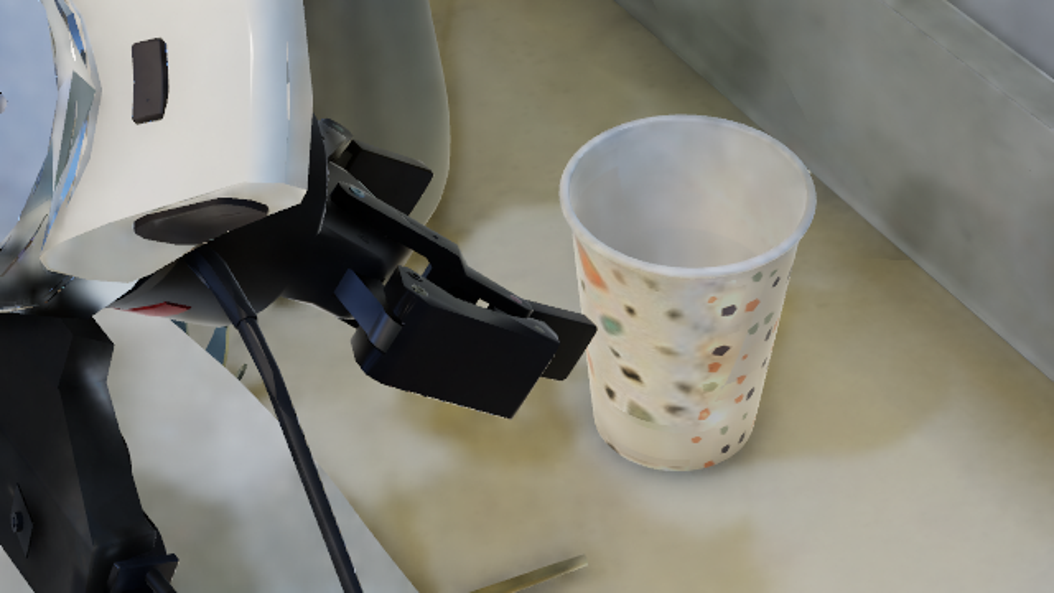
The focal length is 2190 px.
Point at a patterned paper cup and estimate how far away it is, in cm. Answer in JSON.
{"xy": [643, 231], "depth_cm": 80.3}
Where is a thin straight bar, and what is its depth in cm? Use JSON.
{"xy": [532, 575], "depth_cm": 75.8}
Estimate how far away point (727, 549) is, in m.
0.775
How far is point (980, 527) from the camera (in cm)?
78.4
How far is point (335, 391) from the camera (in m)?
0.830
